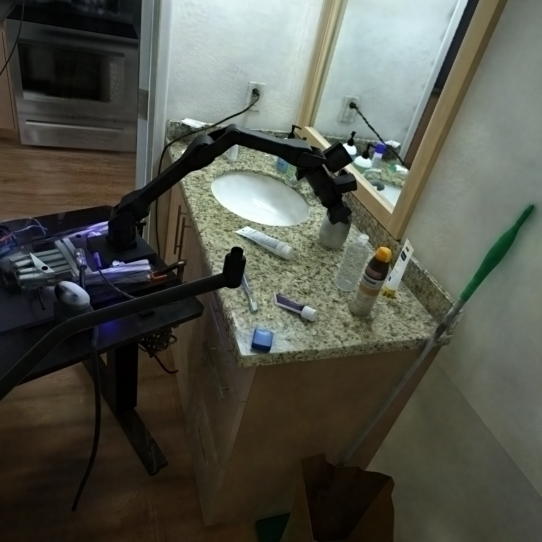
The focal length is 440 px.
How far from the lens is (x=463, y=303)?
101.7cm

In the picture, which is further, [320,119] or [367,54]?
[320,119]

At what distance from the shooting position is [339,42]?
160.6 centimetres

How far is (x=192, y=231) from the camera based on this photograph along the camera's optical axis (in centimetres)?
150.1

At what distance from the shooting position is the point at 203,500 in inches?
55.08

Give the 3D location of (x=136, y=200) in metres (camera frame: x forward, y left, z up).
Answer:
(1.141, 0.348, 0.183)

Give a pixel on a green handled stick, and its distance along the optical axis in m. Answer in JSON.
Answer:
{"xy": [503, 248], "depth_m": 0.939}

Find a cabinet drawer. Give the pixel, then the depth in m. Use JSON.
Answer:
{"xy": [209, 375], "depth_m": 1.303}

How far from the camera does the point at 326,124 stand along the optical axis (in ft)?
5.61

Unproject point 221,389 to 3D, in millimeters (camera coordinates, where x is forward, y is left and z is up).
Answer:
(1109, 125, -299)

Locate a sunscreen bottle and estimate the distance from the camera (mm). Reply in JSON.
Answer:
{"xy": [369, 282], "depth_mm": 1045}

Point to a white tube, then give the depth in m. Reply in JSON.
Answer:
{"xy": [392, 283], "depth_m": 1.178}

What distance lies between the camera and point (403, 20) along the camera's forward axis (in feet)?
4.18

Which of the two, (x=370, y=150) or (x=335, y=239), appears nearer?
(x=335, y=239)

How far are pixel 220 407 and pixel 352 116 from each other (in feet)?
3.48

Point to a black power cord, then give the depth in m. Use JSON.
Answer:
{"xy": [255, 91], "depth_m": 1.760}

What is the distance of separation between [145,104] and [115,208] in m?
0.84

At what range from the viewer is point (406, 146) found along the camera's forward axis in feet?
4.18

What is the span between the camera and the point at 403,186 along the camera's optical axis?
1293 millimetres

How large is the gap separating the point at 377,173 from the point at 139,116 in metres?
1.08

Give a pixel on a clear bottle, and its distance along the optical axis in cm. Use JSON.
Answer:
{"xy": [352, 267], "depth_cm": 113.3}

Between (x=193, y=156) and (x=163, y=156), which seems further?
(x=163, y=156)

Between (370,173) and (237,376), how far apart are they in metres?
0.80
